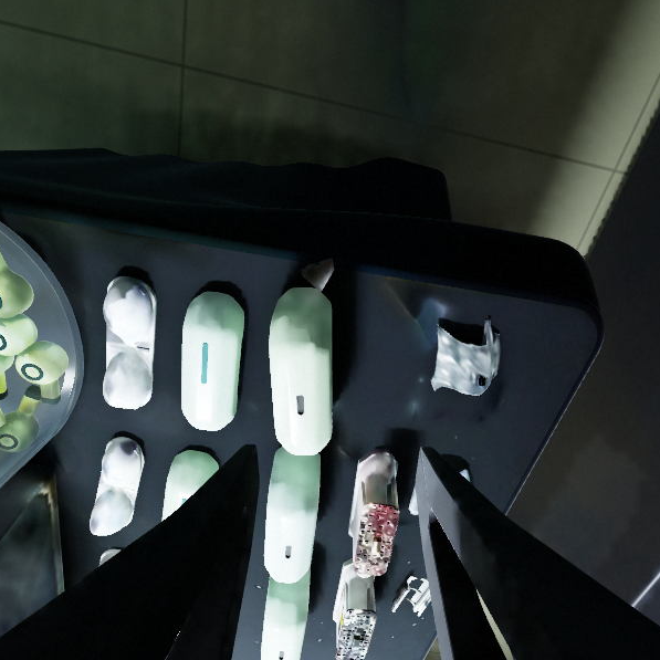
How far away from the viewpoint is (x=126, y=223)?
13.8 cm

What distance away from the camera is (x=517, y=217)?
0.400 metres

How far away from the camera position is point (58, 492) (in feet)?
0.624

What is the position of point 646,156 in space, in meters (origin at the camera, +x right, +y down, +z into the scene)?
(0.263, -0.144, 0.339)

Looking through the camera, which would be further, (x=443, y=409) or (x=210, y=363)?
(x=443, y=409)

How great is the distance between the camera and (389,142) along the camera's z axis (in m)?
0.372

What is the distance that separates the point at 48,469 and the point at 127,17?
1.160 feet

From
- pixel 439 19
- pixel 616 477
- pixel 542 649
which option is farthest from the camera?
pixel 439 19

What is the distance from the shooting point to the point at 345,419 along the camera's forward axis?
6.76 inches

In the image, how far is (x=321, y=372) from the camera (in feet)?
0.425

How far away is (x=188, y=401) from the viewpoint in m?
0.152

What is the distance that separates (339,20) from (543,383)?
13.06 inches

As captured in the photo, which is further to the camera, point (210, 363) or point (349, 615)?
point (349, 615)

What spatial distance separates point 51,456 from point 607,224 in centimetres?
44.6

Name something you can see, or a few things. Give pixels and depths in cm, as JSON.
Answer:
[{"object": "lid insert", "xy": [126, 303], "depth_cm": 13.9}, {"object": "curved fragment", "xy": [463, 368], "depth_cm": 15.2}, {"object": "pale green casing", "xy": [205, 345], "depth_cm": 14.1}, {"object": "pale green bottom shell", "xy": [294, 396], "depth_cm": 13.1}]

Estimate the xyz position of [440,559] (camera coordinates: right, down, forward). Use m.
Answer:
(0.024, 0.050, 0.088)

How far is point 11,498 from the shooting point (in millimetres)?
166

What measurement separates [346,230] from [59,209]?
0.323 feet
